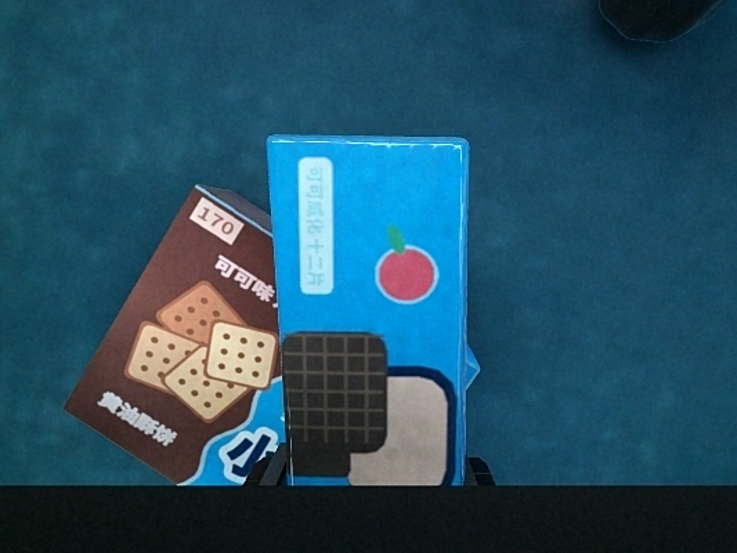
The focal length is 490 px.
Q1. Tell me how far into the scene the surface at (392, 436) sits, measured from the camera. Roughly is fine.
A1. ~13 cm

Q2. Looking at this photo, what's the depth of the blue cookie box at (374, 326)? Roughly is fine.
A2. ~13 cm

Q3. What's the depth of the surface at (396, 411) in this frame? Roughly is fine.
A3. ~13 cm

